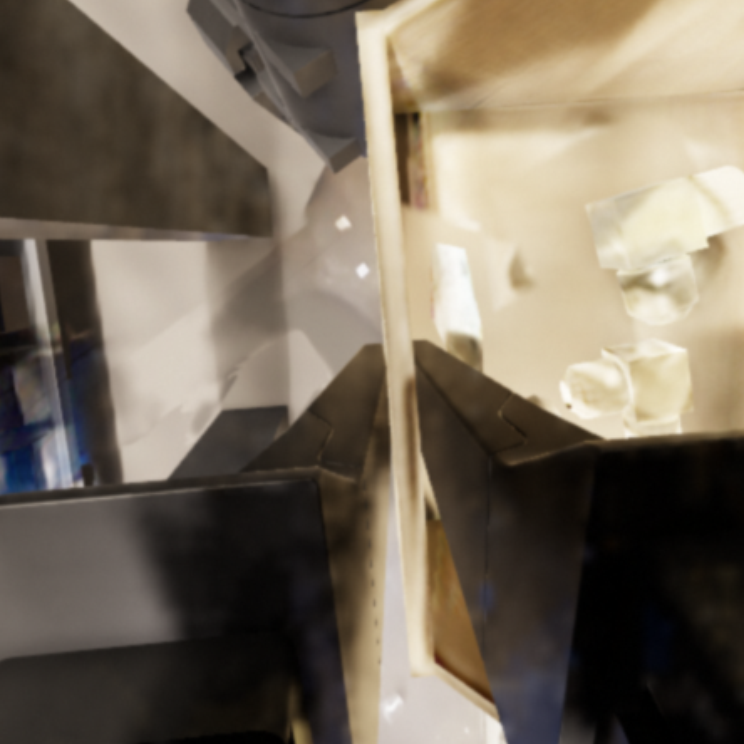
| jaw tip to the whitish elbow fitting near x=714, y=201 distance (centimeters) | 9.5 |
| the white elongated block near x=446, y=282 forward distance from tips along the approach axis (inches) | 1.6 |
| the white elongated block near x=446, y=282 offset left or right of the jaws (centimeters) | right: 1.9 |
